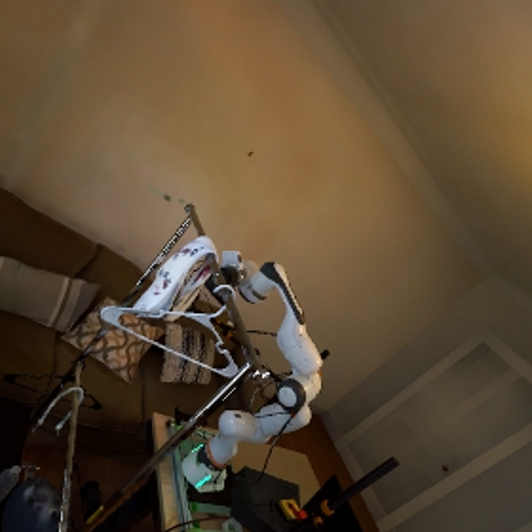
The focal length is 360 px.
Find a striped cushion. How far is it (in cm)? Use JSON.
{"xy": [59, 301], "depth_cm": 203.6}
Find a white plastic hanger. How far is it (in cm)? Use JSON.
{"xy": [111, 312], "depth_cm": 82.9}
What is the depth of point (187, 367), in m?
2.417
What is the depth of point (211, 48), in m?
2.055
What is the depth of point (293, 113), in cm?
239.0
